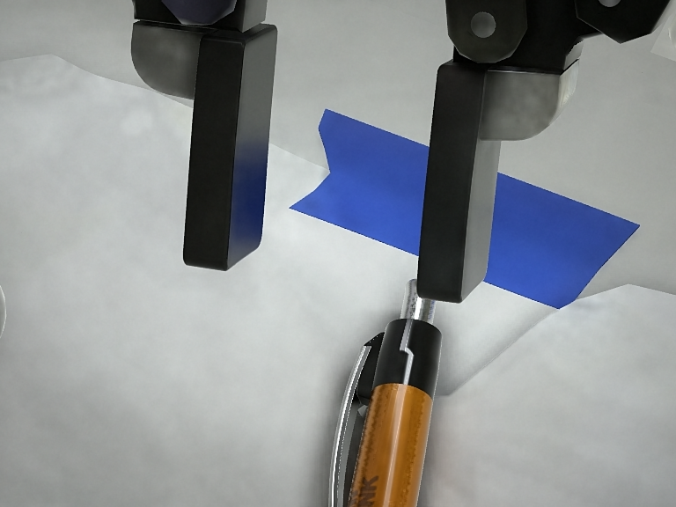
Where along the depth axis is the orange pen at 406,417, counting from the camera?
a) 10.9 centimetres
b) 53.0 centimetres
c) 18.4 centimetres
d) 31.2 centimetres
b

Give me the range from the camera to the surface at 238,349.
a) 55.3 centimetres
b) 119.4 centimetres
a

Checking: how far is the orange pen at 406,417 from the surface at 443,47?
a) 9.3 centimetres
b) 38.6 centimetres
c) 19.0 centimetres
a

